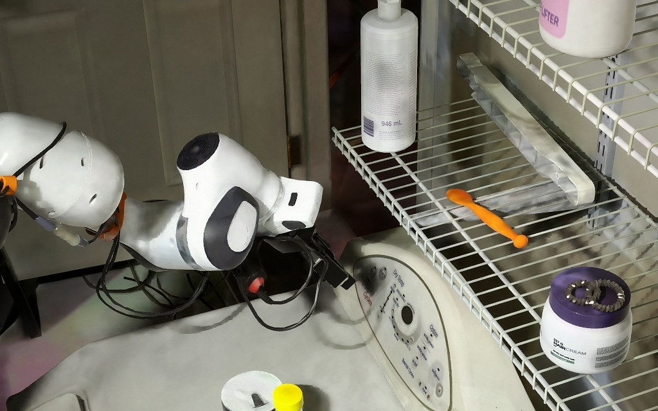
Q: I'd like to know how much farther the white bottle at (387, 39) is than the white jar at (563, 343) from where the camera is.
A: Around 0.30 metres.
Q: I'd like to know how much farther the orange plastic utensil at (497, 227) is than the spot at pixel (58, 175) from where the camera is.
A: Around 0.24 metres.
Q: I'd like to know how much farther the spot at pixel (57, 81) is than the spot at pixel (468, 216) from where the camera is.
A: Around 1.27 metres.
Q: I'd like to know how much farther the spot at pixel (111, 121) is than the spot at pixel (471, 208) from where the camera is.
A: Around 1.37 metres.
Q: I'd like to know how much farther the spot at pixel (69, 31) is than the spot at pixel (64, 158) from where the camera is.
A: Around 1.48 metres.
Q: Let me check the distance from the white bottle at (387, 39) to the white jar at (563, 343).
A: Around 0.52 metres.
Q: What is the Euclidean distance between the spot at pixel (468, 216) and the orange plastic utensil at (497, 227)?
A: Around 0.05 metres.
